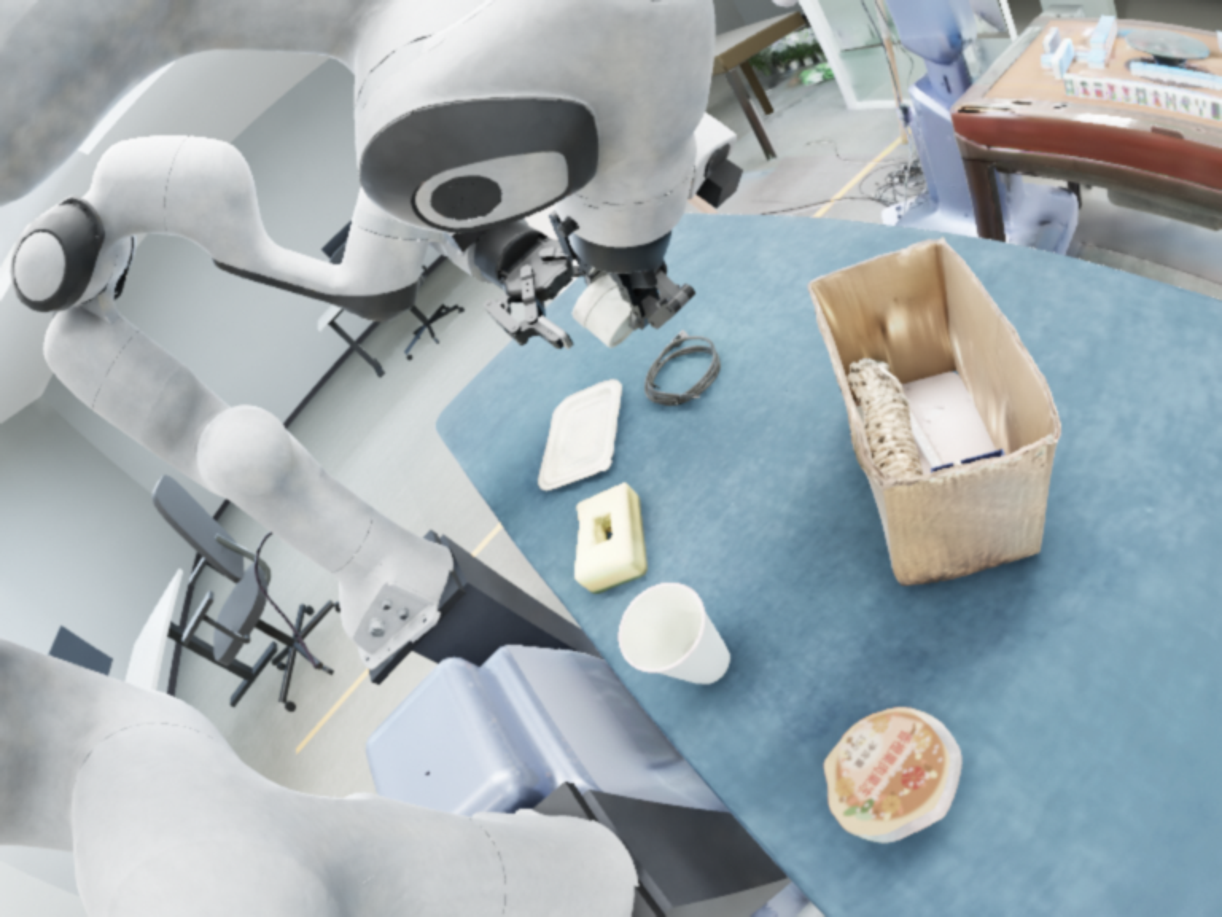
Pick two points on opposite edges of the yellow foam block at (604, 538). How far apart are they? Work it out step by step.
Actual size ≈ 7.5 cm
Opposite edges: (577, 541), (644, 534)
Size in pixels = √((644 - 577)² + (541 - 534)²) = 67 px
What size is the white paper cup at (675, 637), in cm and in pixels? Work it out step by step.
Actual size ≈ 7.0 cm
Opposite edges: (628, 663), (709, 620)
Size in pixels = √((709 - 628)² + (663 - 620)²) = 92 px
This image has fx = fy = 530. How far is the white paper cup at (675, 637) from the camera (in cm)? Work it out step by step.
Depth = focal length · actual size / size in pixels = 530 · 7.0 / 92 = 40.3 cm
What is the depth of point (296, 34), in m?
0.179
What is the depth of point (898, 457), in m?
0.377
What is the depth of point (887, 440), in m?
0.390
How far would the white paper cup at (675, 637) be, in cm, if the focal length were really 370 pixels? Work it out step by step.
Depth = focal length · actual size / size in pixels = 370 · 7.0 / 92 = 28.2 cm
